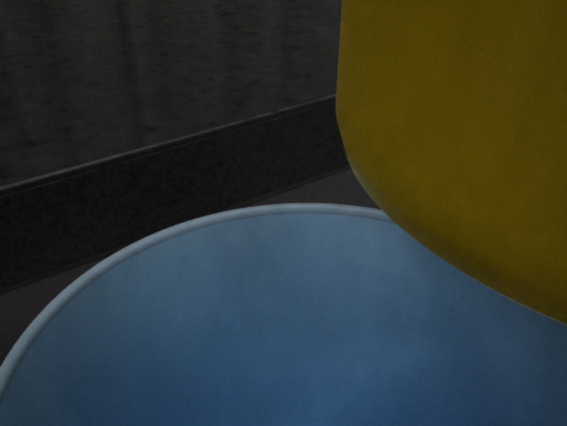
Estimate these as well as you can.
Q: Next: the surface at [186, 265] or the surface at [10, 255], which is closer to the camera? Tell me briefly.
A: The surface at [186, 265] is nearer.
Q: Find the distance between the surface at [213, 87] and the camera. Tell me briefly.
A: Depth: 24.1 cm.
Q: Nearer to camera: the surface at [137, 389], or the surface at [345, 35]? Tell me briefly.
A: Looks like the surface at [345, 35].
